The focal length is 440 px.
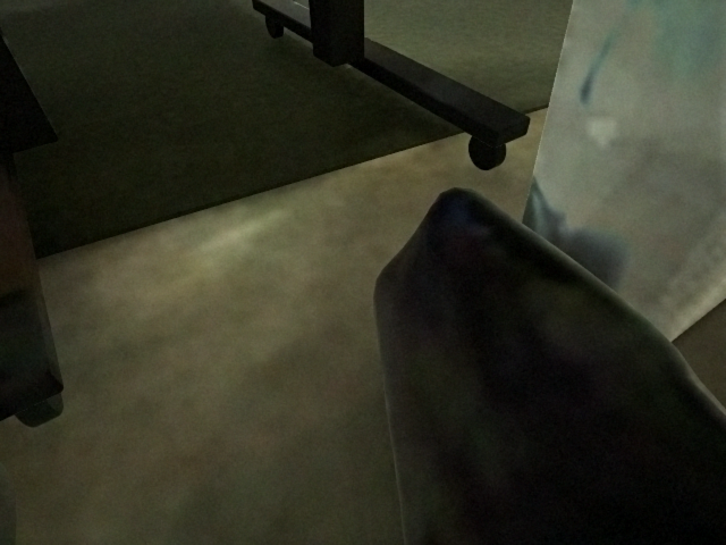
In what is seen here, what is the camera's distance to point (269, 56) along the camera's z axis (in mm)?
1049

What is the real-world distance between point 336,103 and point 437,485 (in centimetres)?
77.7

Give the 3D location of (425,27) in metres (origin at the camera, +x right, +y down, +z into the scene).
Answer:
(0.166, -0.645, 1.160)

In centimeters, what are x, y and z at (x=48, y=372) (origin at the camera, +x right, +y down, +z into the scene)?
(-24.7, 7.9, 34.6)

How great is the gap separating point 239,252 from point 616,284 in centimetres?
44.0

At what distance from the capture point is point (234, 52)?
1.07 meters

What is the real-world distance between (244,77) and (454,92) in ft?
1.67

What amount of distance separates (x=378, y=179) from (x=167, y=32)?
2.996ft

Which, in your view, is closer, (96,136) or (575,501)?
(575,501)

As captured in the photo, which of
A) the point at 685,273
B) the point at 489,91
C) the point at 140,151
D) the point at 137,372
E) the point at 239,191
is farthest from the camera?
the point at 489,91

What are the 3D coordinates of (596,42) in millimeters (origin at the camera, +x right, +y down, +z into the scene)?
(196, -193, 369)

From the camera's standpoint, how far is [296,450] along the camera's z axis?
392 mm

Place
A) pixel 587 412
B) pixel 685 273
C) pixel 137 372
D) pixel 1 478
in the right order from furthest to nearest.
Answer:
pixel 137 372 → pixel 685 273 → pixel 587 412 → pixel 1 478

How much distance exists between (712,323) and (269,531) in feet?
1.62

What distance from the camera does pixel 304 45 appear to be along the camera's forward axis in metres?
1.09

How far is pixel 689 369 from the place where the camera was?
0.17 metres

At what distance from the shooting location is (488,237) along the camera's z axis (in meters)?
0.23

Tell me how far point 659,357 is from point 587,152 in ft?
1.03

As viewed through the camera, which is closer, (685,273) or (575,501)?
(575,501)

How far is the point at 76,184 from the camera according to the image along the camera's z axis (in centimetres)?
68.6

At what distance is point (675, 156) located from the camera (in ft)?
1.12

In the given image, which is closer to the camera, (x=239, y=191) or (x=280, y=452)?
(x=280, y=452)

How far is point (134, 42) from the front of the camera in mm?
1148
